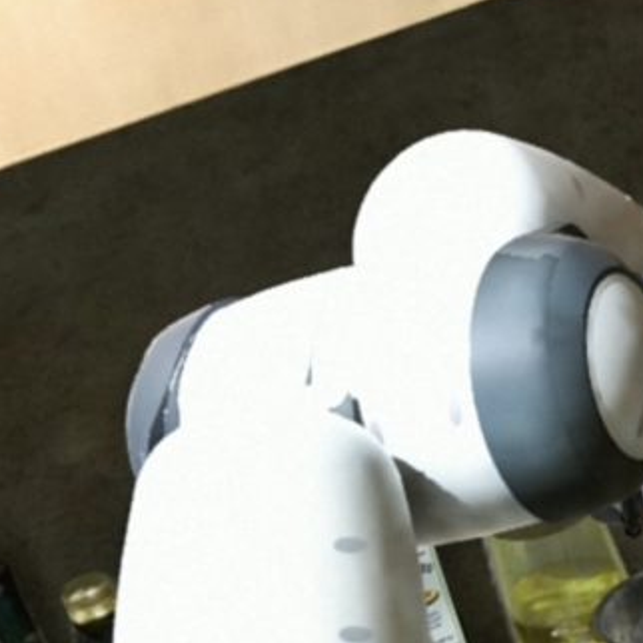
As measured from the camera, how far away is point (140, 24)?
1144 mm

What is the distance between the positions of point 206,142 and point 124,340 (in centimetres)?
15.5

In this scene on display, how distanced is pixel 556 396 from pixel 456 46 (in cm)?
78.2

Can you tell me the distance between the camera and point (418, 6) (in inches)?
45.68

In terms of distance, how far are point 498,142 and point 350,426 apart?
18.8 cm

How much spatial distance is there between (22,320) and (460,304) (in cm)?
79.6

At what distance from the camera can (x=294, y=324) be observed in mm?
794

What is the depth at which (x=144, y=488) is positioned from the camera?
0.724 m

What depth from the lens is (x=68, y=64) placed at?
45.12 inches

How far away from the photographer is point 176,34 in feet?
3.766

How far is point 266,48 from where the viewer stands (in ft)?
3.796

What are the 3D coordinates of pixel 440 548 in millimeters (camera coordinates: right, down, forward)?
(90, 171, 1621)

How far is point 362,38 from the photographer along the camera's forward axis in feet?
3.813

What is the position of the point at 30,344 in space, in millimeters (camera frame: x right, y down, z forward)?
(-203, 16, 1519)

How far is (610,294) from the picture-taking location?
0.757 meters

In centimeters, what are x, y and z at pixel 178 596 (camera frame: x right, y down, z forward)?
(-4.6, 8.8, 69.3)
